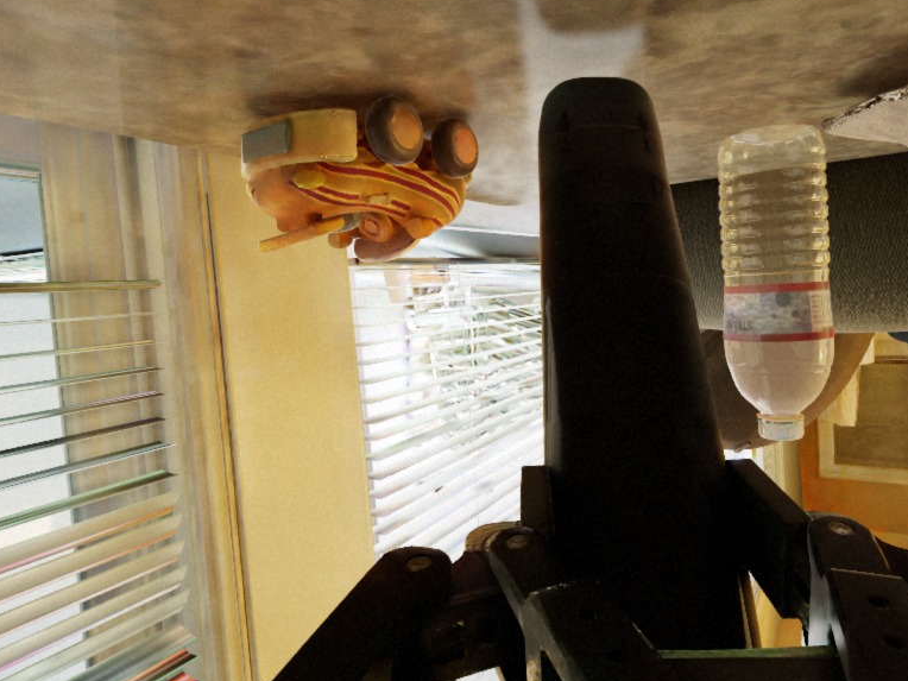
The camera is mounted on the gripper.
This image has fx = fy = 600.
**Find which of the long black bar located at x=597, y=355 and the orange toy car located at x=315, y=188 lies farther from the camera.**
Looks like the orange toy car.

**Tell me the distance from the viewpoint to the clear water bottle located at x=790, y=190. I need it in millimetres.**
The clear water bottle located at x=790, y=190 sits about 349 millimetres away.

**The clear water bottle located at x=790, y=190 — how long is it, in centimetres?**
That's around 18 centimetres.

